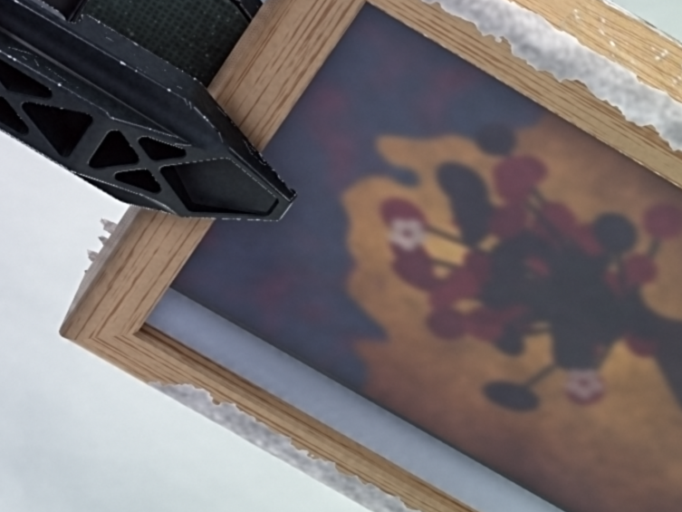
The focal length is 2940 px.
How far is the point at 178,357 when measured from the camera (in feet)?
1.94

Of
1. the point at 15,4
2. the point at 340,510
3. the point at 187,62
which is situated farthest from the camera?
the point at 340,510

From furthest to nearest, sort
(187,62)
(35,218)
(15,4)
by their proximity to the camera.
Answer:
1. (35,218)
2. (187,62)
3. (15,4)

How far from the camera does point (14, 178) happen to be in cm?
83.1

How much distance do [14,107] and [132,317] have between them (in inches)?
2.48

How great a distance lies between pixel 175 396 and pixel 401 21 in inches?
4.14

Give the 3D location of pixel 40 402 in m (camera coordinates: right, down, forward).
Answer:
(-0.081, 0.039, 0.790)

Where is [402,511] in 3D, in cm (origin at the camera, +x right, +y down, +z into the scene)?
(1.3, 5.2, 60.3)

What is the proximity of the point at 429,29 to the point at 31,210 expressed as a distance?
1.021 ft

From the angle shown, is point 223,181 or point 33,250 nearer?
point 223,181

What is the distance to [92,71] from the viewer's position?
21.36 inches

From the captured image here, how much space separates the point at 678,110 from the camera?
53.6 cm

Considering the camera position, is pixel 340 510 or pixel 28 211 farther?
pixel 28 211

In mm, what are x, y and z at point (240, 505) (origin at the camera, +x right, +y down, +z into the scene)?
(-26, 65, 772)

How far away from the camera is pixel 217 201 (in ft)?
1.84

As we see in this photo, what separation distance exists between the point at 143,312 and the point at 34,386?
21.3 centimetres

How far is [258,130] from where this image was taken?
55.4 centimetres

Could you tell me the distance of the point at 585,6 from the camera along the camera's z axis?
0.54 meters

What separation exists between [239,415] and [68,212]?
0.24 meters

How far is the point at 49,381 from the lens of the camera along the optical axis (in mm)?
794

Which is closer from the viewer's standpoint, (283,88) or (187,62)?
(283,88)

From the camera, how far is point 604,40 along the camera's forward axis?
53.9 centimetres

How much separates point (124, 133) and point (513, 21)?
7.5cm
